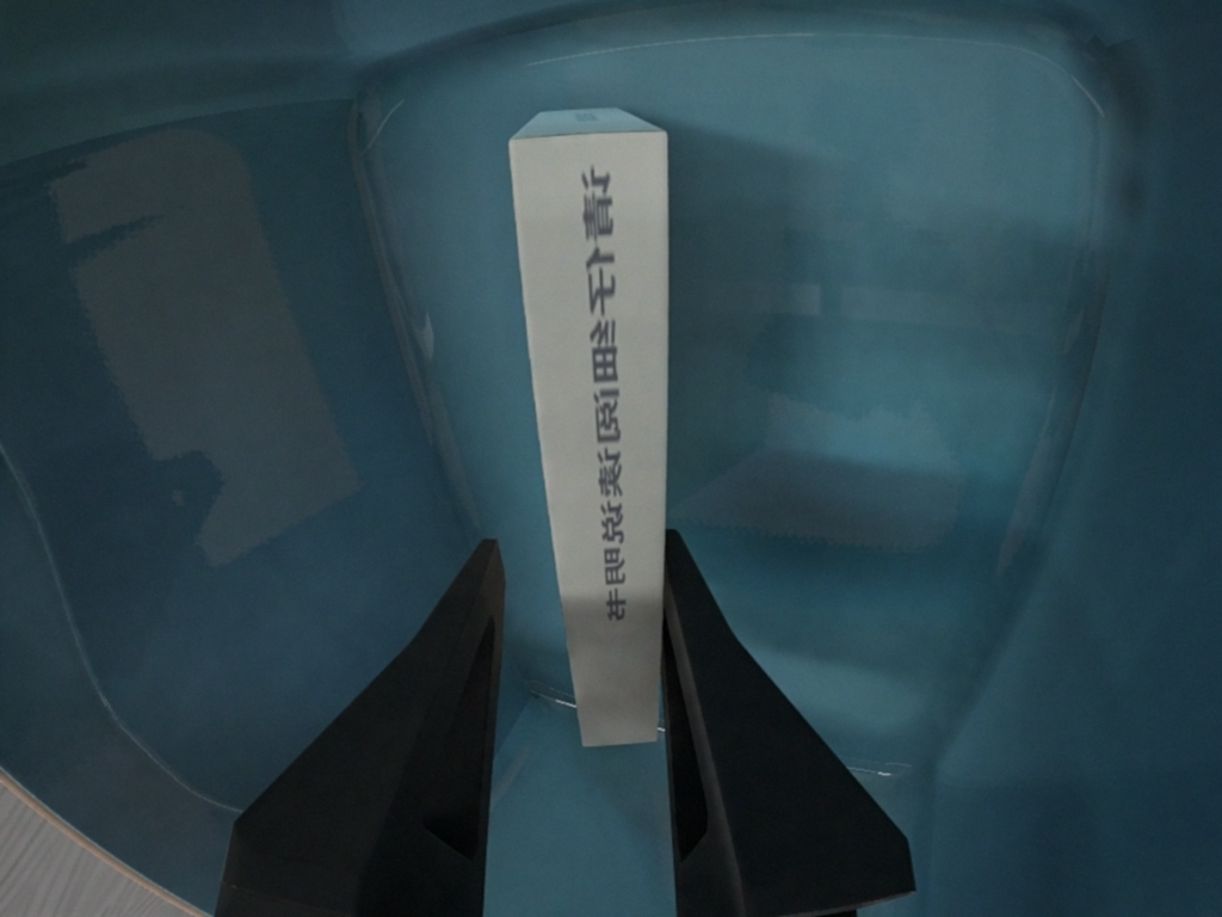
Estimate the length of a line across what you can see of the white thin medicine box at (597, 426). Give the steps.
Actual size ≈ 1.7 cm
Edges: (537, 426), (667, 426)
Size in pixels = 667 - 537 = 130 px
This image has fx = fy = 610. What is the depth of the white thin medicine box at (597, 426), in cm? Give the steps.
Distance = focal length * actual size / size in pixels = 610 * 1.7 / 130 = 8.0 cm
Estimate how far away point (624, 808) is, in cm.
21.9
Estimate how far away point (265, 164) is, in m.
0.12
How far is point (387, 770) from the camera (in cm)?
6.4
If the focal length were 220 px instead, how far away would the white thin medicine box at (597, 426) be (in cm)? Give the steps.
Distance = focal length * actual size / size in pixels = 220 * 1.7 / 130 = 2.9 cm
